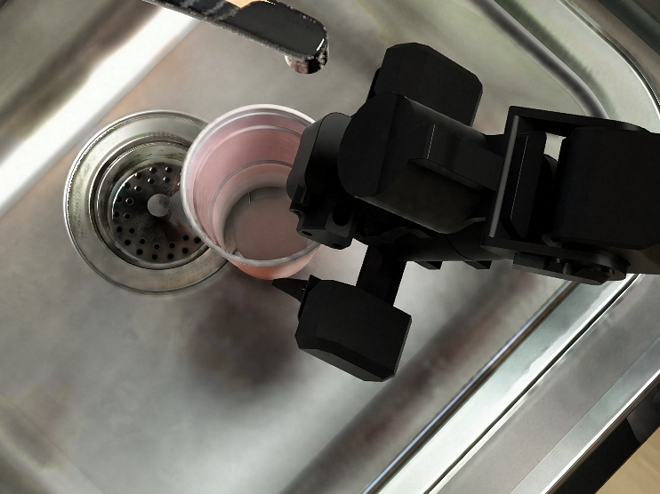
Question: How far back from the lens is pixel 26,476? Reply in plain English.
Answer: The camera sees pixel 26,476 at a depth of 4.9 feet.

Question: How much distance lies between pixel 26,476 and pixel 493,180, point to point? Reply in plain English.
Answer: Straight-line distance, pixel 26,476 to pixel 493,180: 1.3 feet.

Question: is pixel 420,195 more distant from the lens than pixel 79,74
(Y/N)
Answer: N

Question: Less than 9 feet from the camera: is that where pixel 319,480 is? (Y/N)
Answer: Y

